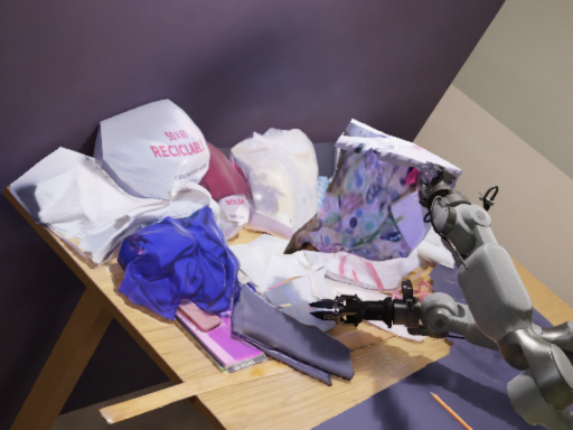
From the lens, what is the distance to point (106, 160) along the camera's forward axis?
8.035ft

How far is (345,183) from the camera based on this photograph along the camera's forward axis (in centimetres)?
246.6

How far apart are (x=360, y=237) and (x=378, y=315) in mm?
214

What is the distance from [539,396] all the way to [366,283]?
1.042 meters

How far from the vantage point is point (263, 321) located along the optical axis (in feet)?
7.934

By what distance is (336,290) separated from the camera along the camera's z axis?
2786 mm

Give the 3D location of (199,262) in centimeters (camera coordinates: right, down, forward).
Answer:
(-18.9, 10.3, 236.4)

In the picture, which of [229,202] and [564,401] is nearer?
[564,401]

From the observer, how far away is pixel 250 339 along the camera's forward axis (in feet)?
7.748

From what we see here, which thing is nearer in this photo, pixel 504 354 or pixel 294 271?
pixel 504 354

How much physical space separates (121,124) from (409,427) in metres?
0.960

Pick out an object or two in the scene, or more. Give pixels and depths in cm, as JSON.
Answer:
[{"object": "large white shopping bag", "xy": [160, 155], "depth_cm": 246.7}, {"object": "crumpled royal blue cloth", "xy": [177, 259], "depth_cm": 232.0}, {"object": "magenta book", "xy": [219, 338], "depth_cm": 232.6}, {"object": "folded dark grey cloth", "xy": [299, 355], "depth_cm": 241.8}]

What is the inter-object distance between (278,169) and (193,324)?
25.53 inches

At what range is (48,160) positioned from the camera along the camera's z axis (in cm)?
244.0

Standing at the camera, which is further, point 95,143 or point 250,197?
point 250,197

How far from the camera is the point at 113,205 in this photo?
2.355m

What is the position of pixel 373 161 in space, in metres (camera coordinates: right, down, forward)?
(0.195, -0.119, 2.441)

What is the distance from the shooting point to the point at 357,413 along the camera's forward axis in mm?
2377
